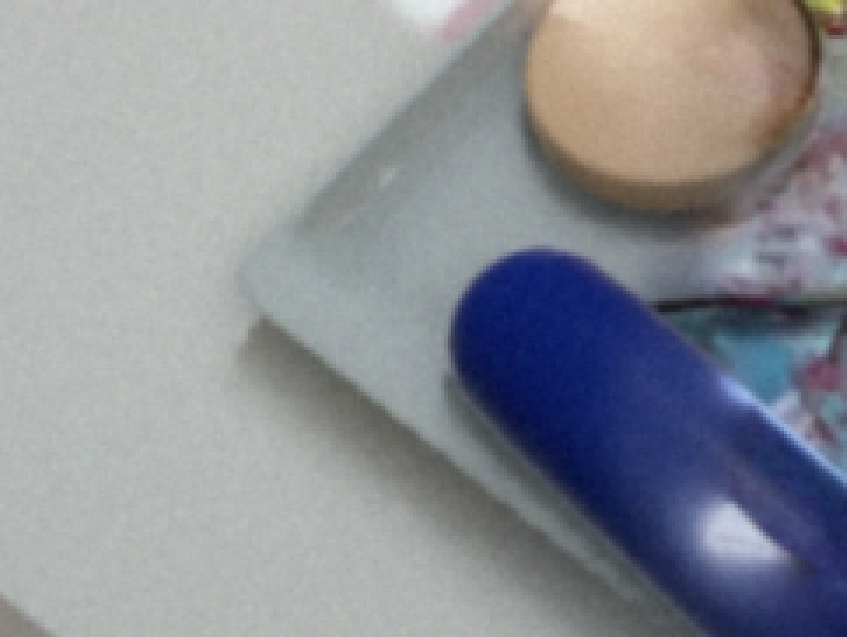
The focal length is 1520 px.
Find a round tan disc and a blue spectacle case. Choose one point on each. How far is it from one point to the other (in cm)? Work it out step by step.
Round tan disc: at (614, 64), depth ≈ 55.3 cm
Blue spectacle case: at (796, 631), depth ≈ 39.6 cm
Gap across the image ≈ 16.2 cm
Depth gap = 55.3 − 39.6 = 15.7 cm
Straight-line distance = √(gap across the image² + depth gap²) = √(16.2² + 15.7²) = 22.6 cm
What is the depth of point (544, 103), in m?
0.549
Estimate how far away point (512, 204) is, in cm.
55.1
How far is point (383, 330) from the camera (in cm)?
50.4
